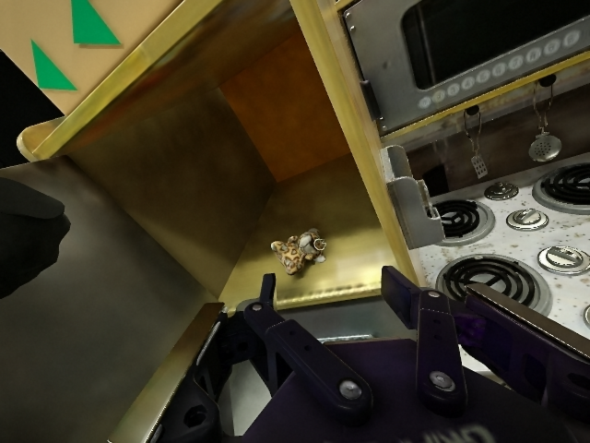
Q: From this vantage point, how far off is the hob knob at x=562, y=260? Answer in a sentence.
A: Its depth is about 33.8 centimeters.
Q: camera to the hanging utensil at x=548, y=139 distance pls
Answer in a sentence.
A: It's roughly 42.2 centimeters from the lens.
Q: how far is the hanging utensil at x=548, y=139 from the spot at pixel x=79, y=16 in real life
Tell me briefly.
A: Looks like 63.6 centimeters.
Q: For the log: distance between the hanging spatula at x=481, y=174 and the spot at pixel x=216, y=237? Tell me briefly.
A: roughly 50.0 centimeters
